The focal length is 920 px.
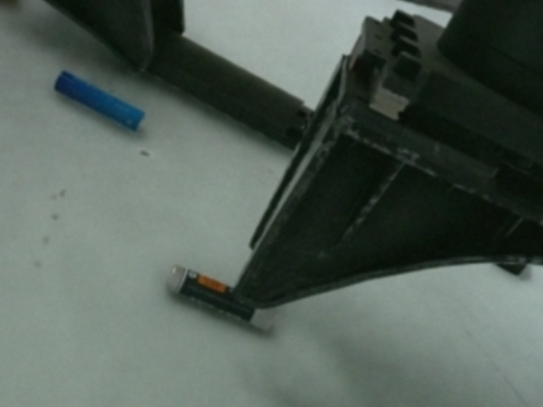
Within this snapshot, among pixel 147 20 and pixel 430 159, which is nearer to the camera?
pixel 430 159

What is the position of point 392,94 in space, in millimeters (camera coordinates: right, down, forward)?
(33, -30, 261)

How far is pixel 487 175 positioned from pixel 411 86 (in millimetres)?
36

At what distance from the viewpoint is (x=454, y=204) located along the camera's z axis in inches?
11.69

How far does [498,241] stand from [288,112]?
0.203 metres

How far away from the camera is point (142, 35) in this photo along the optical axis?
0.450m

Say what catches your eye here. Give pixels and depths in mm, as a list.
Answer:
- blue battery [103,107]: 418 mm
- black battery [213,291]: 345 mm
- black remote control [201,67]: 470 mm

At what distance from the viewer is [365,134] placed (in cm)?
27.1

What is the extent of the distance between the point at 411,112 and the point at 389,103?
0.031 metres

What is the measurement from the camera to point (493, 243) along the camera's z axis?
0.940 feet

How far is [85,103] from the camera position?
1.376 ft

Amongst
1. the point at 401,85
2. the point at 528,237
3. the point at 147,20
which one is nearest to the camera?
the point at 401,85

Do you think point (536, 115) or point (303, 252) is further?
point (303, 252)

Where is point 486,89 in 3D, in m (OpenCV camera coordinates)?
(0.062, -0.033, 0.273)

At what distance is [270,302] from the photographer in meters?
0.315

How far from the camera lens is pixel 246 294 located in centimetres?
31.7

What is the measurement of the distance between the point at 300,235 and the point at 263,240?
0.042 feet

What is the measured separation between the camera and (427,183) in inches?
11.61
